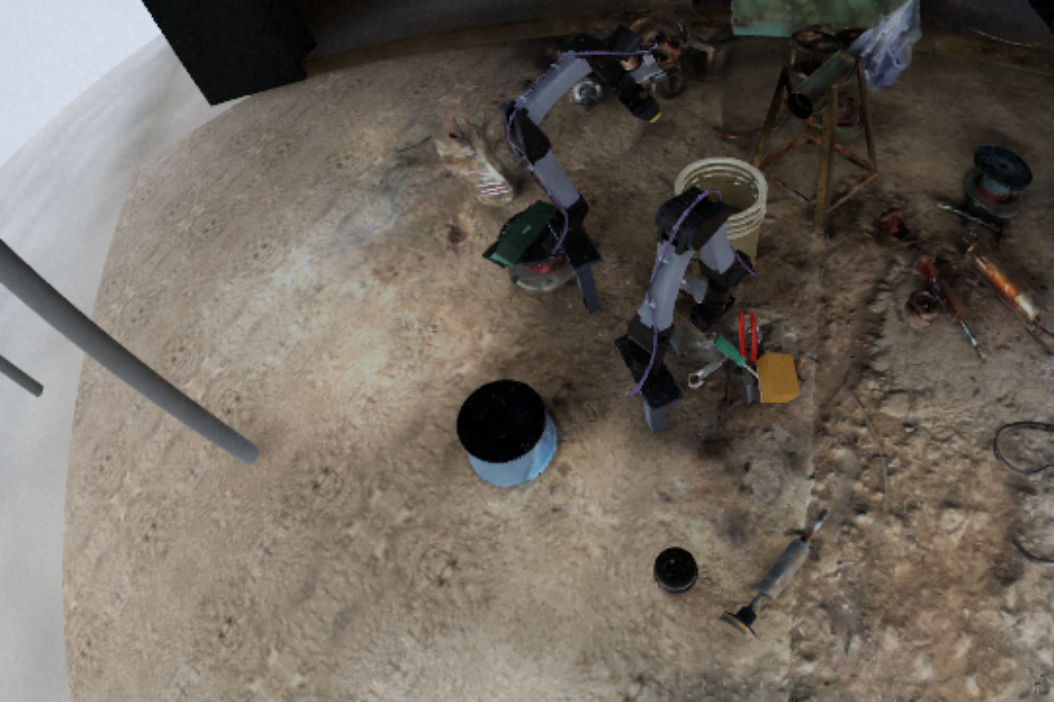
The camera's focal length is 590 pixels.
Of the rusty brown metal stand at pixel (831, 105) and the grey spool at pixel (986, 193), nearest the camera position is the rusty brown metal stand.
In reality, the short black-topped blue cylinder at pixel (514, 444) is 0.7 feet wide.
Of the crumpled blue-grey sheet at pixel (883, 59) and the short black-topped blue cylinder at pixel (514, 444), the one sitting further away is the crumpled blue-grey sheet.
